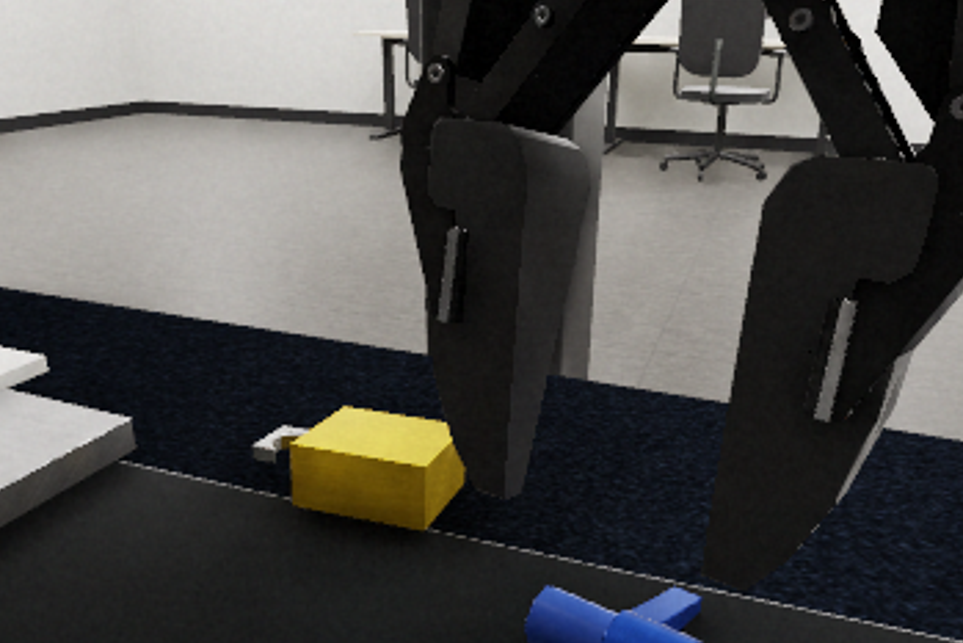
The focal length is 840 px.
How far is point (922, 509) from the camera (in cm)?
27.1
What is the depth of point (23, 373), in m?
0.309
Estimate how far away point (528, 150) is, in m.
0.175
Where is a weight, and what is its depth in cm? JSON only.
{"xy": [412, 473], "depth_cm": 24.2}
